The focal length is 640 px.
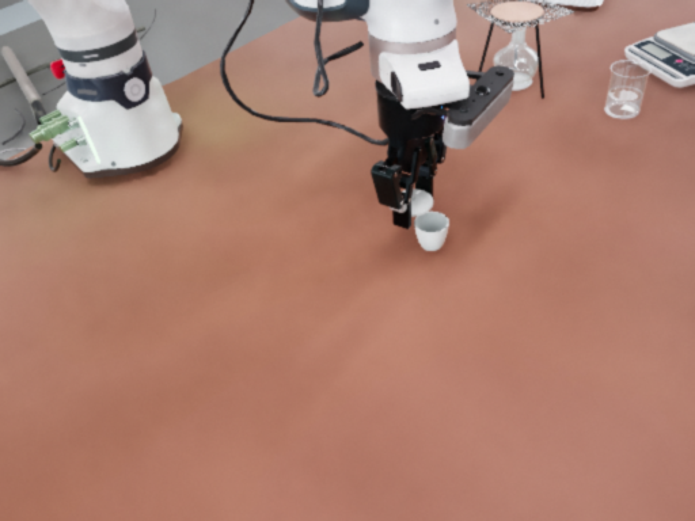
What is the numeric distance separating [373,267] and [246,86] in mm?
569

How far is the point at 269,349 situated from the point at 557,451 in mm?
315

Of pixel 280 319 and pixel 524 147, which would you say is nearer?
pixel 280 319

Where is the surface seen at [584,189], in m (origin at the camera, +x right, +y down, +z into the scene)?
(0.323, -0.097, 0.878)

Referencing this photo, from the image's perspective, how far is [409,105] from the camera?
1.974 feet

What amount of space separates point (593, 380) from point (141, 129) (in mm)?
714

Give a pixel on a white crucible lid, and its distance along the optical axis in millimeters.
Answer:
[418,205], 777 millimeters

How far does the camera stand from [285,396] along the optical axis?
664 millimetres

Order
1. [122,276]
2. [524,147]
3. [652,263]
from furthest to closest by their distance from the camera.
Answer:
[524,147], [122,276], [652,263]

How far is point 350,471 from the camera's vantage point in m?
0.595

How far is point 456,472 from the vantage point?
1.917 feet

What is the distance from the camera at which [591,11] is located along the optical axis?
1308 mm

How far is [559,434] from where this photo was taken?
1.980 feet

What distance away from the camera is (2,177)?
3.405ft

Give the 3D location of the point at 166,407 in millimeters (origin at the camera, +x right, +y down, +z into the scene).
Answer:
(-188, 153, 668)

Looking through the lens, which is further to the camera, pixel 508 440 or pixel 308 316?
pixel 308 316

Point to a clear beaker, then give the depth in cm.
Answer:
(626, 94), 97.0 cm

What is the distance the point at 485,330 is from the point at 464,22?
84.7 centimetres

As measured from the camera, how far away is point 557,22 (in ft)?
4.225
